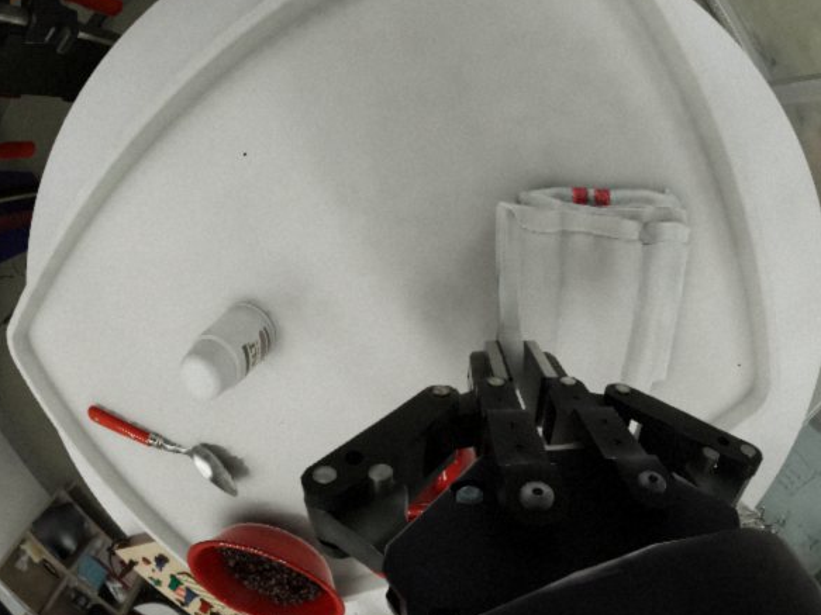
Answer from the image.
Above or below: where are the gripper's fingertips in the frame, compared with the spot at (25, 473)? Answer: above
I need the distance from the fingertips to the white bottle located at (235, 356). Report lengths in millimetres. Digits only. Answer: 146
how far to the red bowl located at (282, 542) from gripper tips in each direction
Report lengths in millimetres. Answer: 168 to the left; 205 down; 46 forward
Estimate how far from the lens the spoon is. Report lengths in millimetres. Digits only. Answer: 282
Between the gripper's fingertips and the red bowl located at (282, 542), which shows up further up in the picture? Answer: the gripper's fingertips
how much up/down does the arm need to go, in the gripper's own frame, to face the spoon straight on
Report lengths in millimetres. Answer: 145 down
